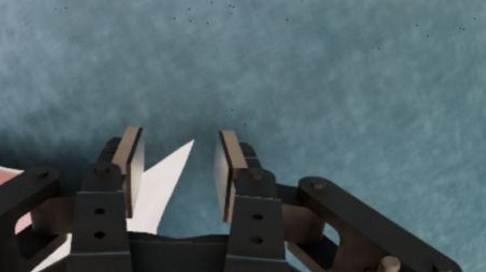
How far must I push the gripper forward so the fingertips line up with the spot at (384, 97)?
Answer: 0.4 inches
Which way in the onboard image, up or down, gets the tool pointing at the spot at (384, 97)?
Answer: Up
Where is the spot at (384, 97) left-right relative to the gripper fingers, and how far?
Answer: Right: 3.7 inches
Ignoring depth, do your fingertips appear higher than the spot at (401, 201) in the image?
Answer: Yes
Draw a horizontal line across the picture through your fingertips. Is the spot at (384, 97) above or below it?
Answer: Above
